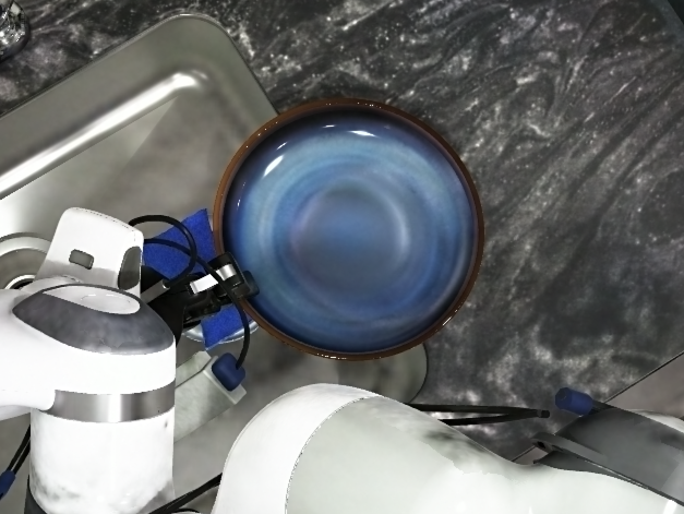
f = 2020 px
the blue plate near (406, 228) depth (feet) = 5
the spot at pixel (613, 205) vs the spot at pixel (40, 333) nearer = spot at pixel (40, 333)
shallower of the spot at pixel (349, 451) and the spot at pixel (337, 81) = spot at pixel (349, 451)
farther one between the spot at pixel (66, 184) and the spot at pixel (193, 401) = spot at pixel (66, 184)
